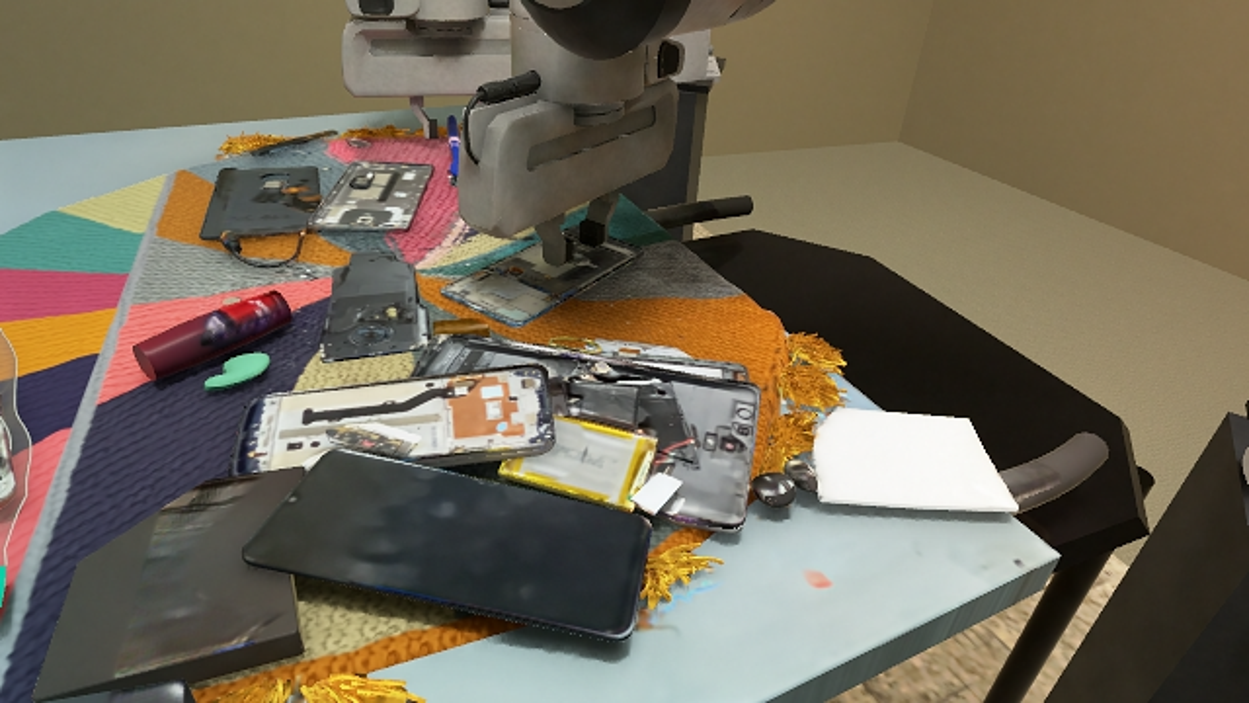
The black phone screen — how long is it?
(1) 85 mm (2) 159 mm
(2) 159 mm
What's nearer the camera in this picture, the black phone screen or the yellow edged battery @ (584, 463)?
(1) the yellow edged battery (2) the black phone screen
(2) the black phone screen
